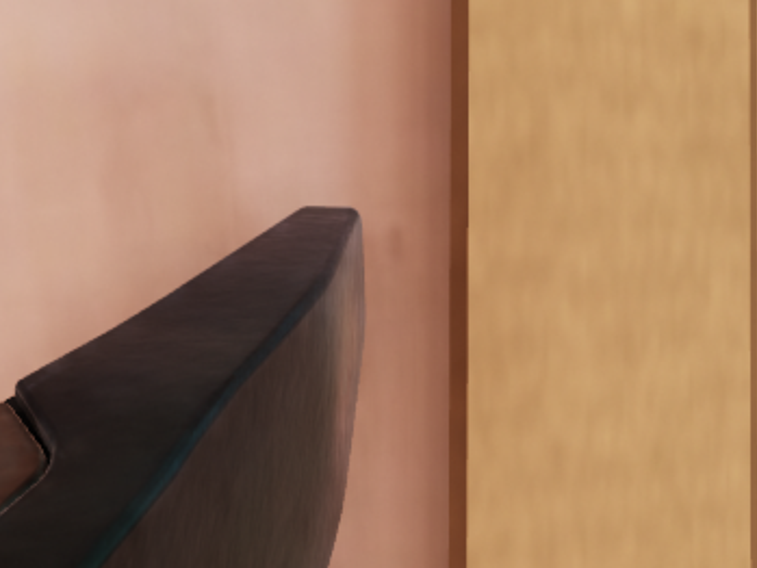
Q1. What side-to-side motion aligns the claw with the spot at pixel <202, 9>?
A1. left by 41 mm

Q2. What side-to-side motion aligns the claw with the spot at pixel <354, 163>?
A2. left by 27 mm

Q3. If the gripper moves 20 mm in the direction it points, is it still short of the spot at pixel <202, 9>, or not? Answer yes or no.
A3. yes

